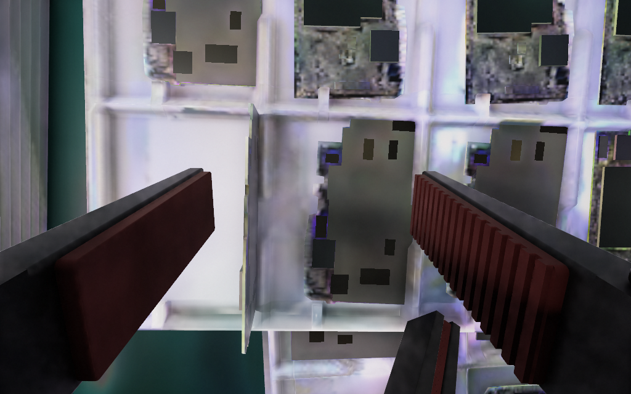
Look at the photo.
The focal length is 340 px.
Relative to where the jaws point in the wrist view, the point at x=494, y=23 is 7cm up.
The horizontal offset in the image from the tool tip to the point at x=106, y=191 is 10cm to the left.
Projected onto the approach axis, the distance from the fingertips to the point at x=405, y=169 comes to 5cm.
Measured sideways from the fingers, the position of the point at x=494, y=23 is 9cm to the right.
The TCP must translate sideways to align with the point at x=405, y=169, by 5cm to the right.
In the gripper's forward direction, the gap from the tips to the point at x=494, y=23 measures 6cm.
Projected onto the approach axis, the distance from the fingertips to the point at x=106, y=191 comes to 4cm.
